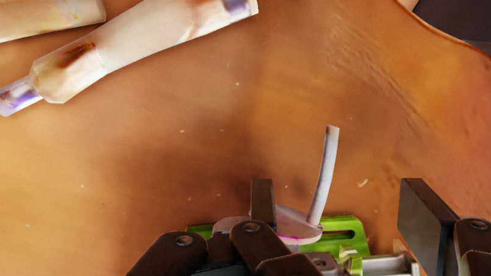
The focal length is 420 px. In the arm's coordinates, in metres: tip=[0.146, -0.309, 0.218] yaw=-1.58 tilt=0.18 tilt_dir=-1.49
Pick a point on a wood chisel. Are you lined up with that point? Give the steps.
Wood chisel: pixel (163, 12)
Going straight down, the gripper lands at: (268, 122)
Offset right in the picture: about -0.067 m
Offset up in the picture: about 0.072 m
Picture right, in the arm's axes = (cos(yaw), sin(yaw)) = (cos(-1.58), sin(-1.58)) = (-0.009, -1.000)
Picture up, in the arm's axes = (-sin(yaw), cos(yaw)) = (1.000, -0.009)
Move = offset right * picture right + offset up * picture up = -0.067 * (-0.009, -1.000) + 0.072 * (1.000, -0.009) = (0.073, 0.066) m
New position = tip + move = (0.146, -0.309) + (0.073, 0.066) = (0.219, -0.243) m
Distance to move = sqrt(0.073^2 + 0.066^2) = 0.098 m
Lined up (within 0.02 m)? 0.098 >= 0.02, so no
